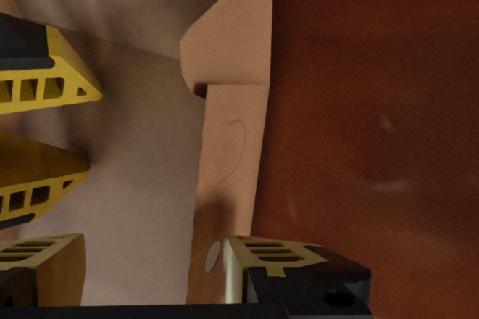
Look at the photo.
the spot at pixel x=287, y=139 approach depth from the fingertips (centimeters) = 2.3
the spot at pixel x=287, y=139 in-plane TCP correction (centimeters; count right and down as positive) = (4.7, -3.3)
